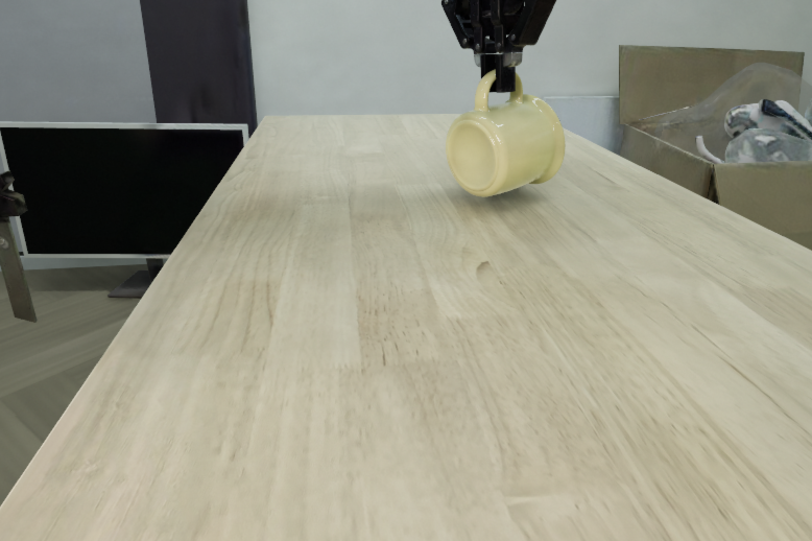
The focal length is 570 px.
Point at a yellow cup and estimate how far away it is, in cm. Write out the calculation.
Location: (493, 154)
Endpoints: (460, 184), (543, 101)
Size in pixels = sqrt((543 - 460)**2 + (184 - 101)**2) = 117 px
True size ~ 11.9 cm
Distance from the camera = focal length * true size / size in pixels = 570 * 11.9 / 117 = 58.0 cm
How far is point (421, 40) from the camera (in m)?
1.99
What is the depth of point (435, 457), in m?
0.24
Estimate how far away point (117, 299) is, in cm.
181.9
